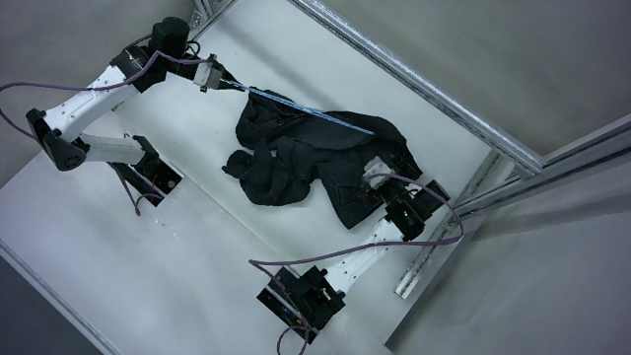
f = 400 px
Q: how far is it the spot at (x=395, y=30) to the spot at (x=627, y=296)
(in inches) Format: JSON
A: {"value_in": 38.3}
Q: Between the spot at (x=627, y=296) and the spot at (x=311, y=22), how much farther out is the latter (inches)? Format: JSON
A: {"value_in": 34.2}
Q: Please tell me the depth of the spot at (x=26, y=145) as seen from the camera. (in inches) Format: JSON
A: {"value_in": 46.3}
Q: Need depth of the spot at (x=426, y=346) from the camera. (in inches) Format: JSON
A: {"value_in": 38.8}
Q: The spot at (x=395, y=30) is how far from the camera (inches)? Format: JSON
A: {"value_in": 49.6}
